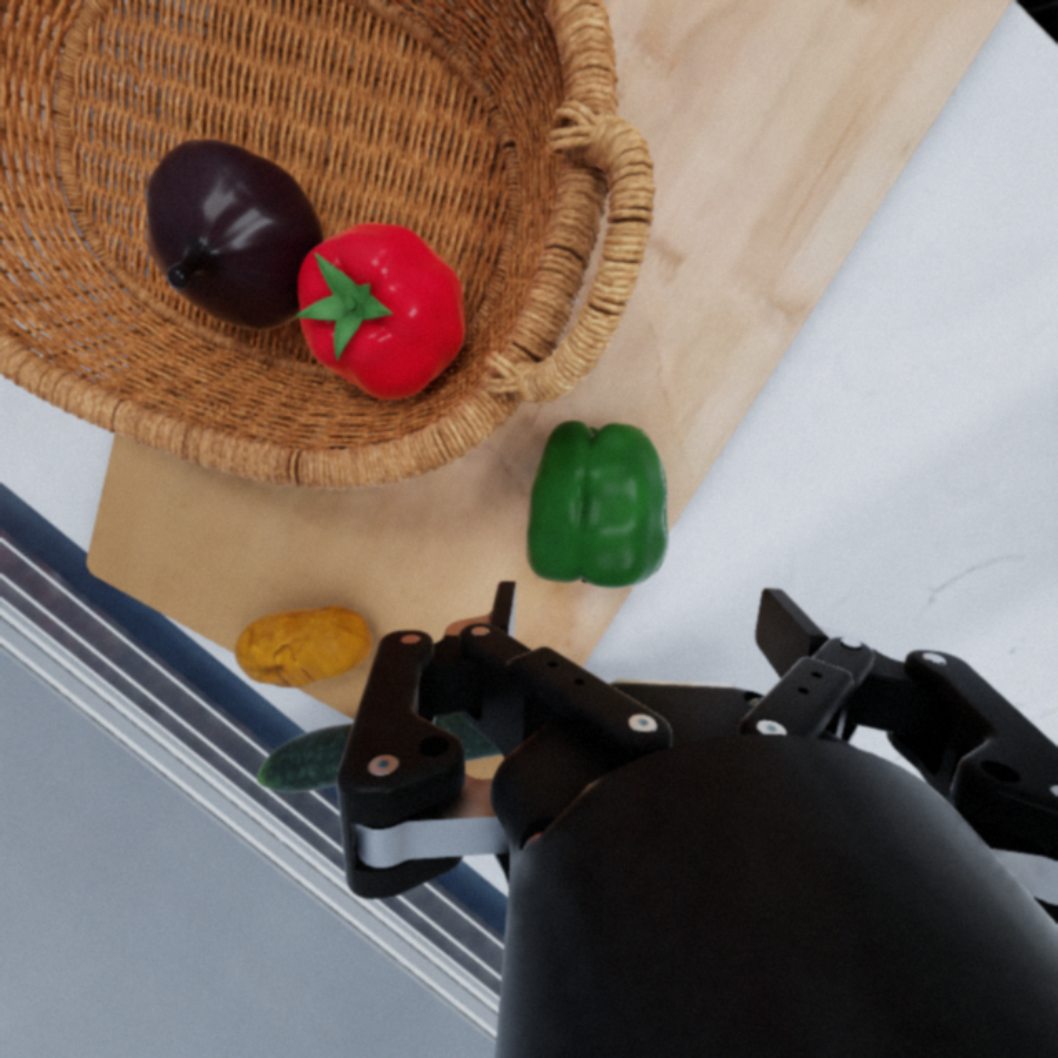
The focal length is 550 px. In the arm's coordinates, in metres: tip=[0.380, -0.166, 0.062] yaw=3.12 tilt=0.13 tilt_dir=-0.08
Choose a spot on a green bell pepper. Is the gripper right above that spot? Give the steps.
Green bell pepper: pixel (587, 480)
Where the gripper would land: (630, 544)
Error right in the picture ≈ -0.023 m
Error up in the picture ≈ 0.031 m
Picture right, in the arm's axes = (cos(yaw), sin(yaw)) = (cos(3.12), sin(3.12)) = (-1.000, 0.022)
Picture up, in the arm's axes = (-sin(yaw), cos(yaw)) = (-0.022, -1.000)
Move = error right × picture right + error up × picture up = -0.023 × (-1.000, 0.022) + 0.031 × (-0.022, -1.000) = (0.022, -0.032) m
Goal = tip + move = (0.380, -0.166) + (0.022, -0.032) = (0.402, -0.198) m
Length of the move = √(0.022² + (-0.032)²) = 0.039 m
Lined up (within 0.02 m)? 0.039 ≥ 0.02, so no
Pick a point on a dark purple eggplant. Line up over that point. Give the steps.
Dark purple eggplant: pixel (237, 258)
Where the gripper would land: (630, 544)
Error right in the picture ≈ -0.191 m
Error up in the picture ≈ 0.127 m
Picture right, in the arm's axes = (cos(yaw), sin(yaw)) = (cos(3.12), sin(3.12)) = (-1.000, 0.022)
Picture up, in the arm's axes = (-sin(yaw), cos(yaw)) = (-0.022, -1.000)
Move = error right × picture right + error up × picture up = -0.191 × (-1.000, 0.022) + 0.127 × (-0.022, -1.000) = (0.188, -0.131) m
Goal = tip + move = (0.380, -0.166) + (0.188, -0.131) = (0.568, -0.297) m
Length of the move = √(0.188² + (-0.131)²) = 0.229 m
Lined up before moving (within 0.02 m)? 0.229 ≥ 0.02, so no
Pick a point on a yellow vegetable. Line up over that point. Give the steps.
Yellow vegetable: pixel (270, 652)
Where the gripper would land: (630, 544)
Error right in the picture ≈ -0.216 m
Error up in the picture ≈ -0.096 m
Picture right, in the arm's axes = (cos(yaw), sin(yaw)) = (cos(3.12), sin(3.12)) = (-1.000, 0.022)
Picture up, in the arm's axes = (-sin(yaw), cos(yaw)) = (-0.022, -1.000)
Move = error right × picture right + error up × picture up = -0.216 × (-1.000, 0.022) + (-0.096) × (-0.022, -1.000) = (0.218, 0.091) m
Goal = tip + move = (0.380, -0.166) + (0.218, 0.091) = (0.598, -0.075) m
Length of the move = √(0.218² + 0.091²) = 0.236 m
Lined up before moving (within 0.02 m)? 0.236 ≥ 0.02, so no
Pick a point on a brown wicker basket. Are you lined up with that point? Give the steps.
Brown wicker basket: pixel (595, 141)
Where the gripper would land: (630, 544)
Error right in the picture ≈ -0.024 m
Error up in the picture ≈ 0.160 m
Picture right, in the arm's axes = (cos(yaw), sin(yaw)) = (cos(3.12), sin(3.12)) = (-1.000, 0.022)
Picture up, in the arm's axes = (-sin(yaw), cos(yaw)) = (-0.022, -1.000)
Move = error right × picture right + error up × picture up = -0.024 × (-1.000, 0.022) + 0.160 × (-0.022, -1.000) = (0.020, -0.161) m
Goal = tip + move = (0.380, -0.166) + (0.020, -0.161) = (0.400, -0.327) m
Length of the move = √(0.020² + (-0.161)²) = 0.162 m
Lined up (within 0.02 m)? 0.162 ≥ 0.02, so no
